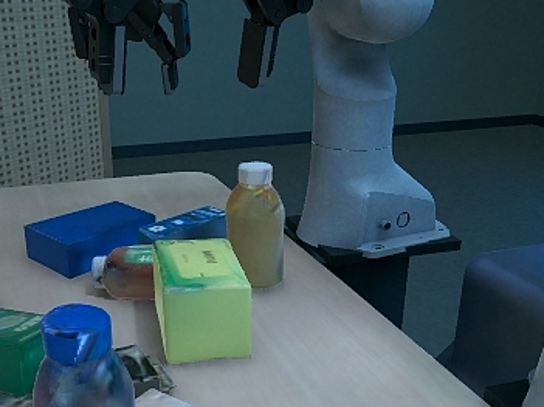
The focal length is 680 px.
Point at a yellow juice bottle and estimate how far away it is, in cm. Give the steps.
Pixel: (258, 220)
Edges: (254, 185), (254, 289)
Span in the image = 289 − 185 = 104 px
Real span ≈ 12.9 cm
Distance = focal length × real span / span in the image = 680 × 12.9 / 104 = 84.3 cm
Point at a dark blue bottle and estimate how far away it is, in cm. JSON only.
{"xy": [65, 398], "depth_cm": 39.6}
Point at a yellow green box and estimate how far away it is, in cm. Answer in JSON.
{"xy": [194, 285], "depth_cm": 65.7}
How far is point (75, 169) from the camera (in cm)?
180.2
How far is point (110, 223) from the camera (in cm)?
92.8
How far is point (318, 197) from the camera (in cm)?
95.0
